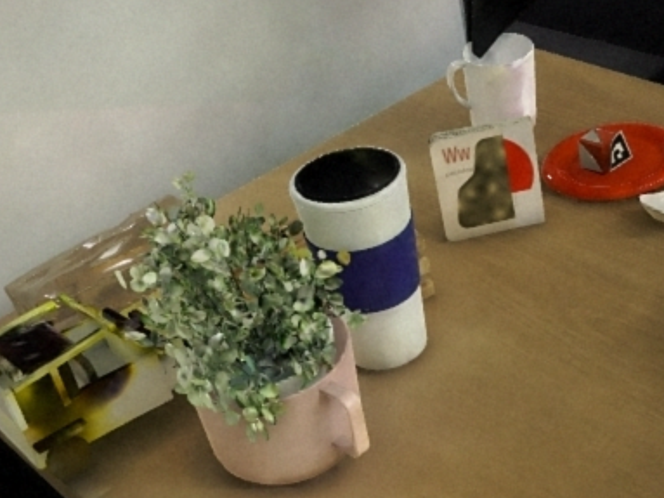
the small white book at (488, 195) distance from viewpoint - 1.20 meters
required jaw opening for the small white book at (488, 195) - 0.09 meters
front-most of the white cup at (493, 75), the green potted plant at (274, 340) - the green potted plant
